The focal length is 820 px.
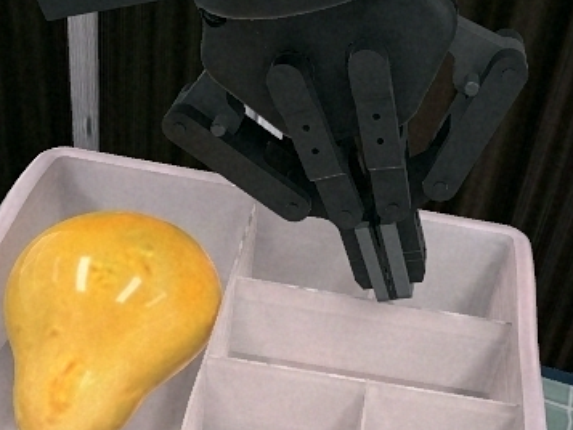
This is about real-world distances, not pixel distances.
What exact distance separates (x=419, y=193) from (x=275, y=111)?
0.06 metres

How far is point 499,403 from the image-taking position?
0.953 ft

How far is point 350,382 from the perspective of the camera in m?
0.29

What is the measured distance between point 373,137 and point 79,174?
6.34 inches

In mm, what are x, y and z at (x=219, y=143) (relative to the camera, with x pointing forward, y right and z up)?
(285, -22, 24)

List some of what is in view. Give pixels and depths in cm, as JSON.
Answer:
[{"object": "yellow pear", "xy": [154, 310], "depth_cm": 29.7}]

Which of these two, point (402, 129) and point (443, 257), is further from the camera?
point (443, 257)

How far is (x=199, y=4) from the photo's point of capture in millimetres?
247

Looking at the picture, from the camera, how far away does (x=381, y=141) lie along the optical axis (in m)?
0.27

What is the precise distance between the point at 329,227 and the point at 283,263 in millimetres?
31

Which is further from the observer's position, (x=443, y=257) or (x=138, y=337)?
(x=443, y=257)

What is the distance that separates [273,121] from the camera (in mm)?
277

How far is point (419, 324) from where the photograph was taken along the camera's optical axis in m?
0.34

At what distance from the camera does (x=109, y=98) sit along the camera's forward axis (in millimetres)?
1103

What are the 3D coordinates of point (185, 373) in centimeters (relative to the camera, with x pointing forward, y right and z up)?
(34.7, -4.0, -6.5)

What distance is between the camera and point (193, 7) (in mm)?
752
